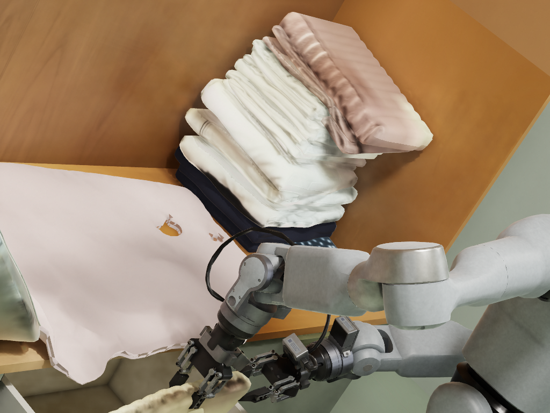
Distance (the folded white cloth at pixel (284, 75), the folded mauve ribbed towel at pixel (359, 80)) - 0.16 meters
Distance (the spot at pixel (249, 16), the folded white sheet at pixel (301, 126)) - 0.27 meters
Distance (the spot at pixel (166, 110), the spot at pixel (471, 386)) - 0.92 meters
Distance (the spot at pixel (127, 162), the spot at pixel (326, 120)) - 0.44 meters
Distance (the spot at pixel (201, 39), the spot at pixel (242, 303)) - 0.82 meters
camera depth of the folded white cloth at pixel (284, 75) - 2.71 meters
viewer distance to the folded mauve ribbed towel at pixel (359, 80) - 2.68 meters
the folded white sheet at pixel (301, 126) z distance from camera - 2.65 meters
